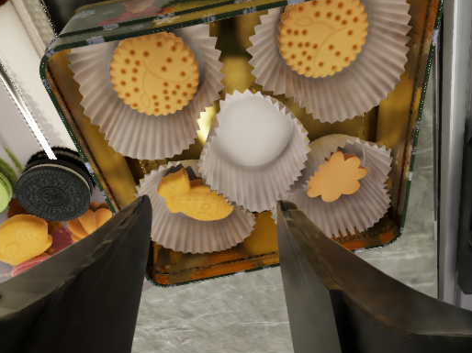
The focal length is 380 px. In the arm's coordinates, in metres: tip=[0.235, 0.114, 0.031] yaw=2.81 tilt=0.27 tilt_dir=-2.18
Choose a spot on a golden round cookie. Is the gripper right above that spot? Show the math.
Golden round cookie: pixel (156, 65)
Spot straight below the gripper: (201, 73)
Error right in the picture ≈ -0.024 m
Error up in the picture ≈ 0.011 m
Picture right, in the arm's axes = (cos(yaw), sin(yaw)) = (cos(2.81), sin(2.81)) = (-0.946, 0.326)
Picture up, in the arm's axes = (-sin(yaw), cos(yaw)) = (-0.326, -0.946)
Move = error right × picture right + error up × picture up = -0.024 × (-0.946, 0.326) + 0.011 × (-0.326, -0.946) = (0.019, -0.018) m
Target = tip + move = (0.235, 0.114) + (0.019, -0.018) = (0.254, 0.096) m
Length of the move = √(0.019² + (-0.018)²) = 0.026 m
Lined up (within 0.02 m)? 0.026 ≥ 0.02, so no
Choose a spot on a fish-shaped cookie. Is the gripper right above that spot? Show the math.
Fish-shaped cookie: pixel (13, 238)
Spot straight below the gripper: (201, 73)
Error right in the picture ≈ -0.136 m
Error up in the picture ≈ -0.104 m
Picture right, in the arm's axes = (cos(yaw), sin(yaw)) = (cos(2.81), sin(2.81)) = (-0.946, 0.326)
Picture up, in the arm's axes = (-sin(yaw), cos(yaw)) = (-0.326, -0.946)
Move = error right × picture right + error up × picture up = -0.136 × (-0.946, 0.326) + (-0.104) × (-0.326, -0.946) = (0.163, 0.054) m
Target = tip + move = (0.235, 0.114) + (0.163, 0.054) = (0.398, 0.168) m
Length of the move = √(0.163² + 0.054²) = 0.172 m
Lined up (within 0.02 m)? 0.172 ≥ 0.02, so no
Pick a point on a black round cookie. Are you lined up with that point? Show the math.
Black round cookie: pixel (50, 186)
Spot straight below the gripper: (201, 73)
Error right in the picture ≈ -0.102 m
Error up in the picture ≈ -0.067 m
Picture right, in the arm's axes = (cos(yaw), sin(yaw)) = (cos(2.81), sin(2.81)) = (-0.946, 0.326)
Picture up, in the arm's axes = (-sin(yaw), cos(yaw)) = (-0.326, -0.946)
Move = error right × picture right + error up × picture up = -0.102 × (-0.946, 0.326) + (-0.067) × (-0.326, -0.946) = (0.118, 0.030) m
Target = tip + move = (0.235, 0.114) + (0.118, 0.030) = (0.353, 0.144) m
Length of the move = √(0.118² + 0.030²) = 0.122 m
Lined up (within 0.02 m)? 0.122 ≥ 0.02, so no
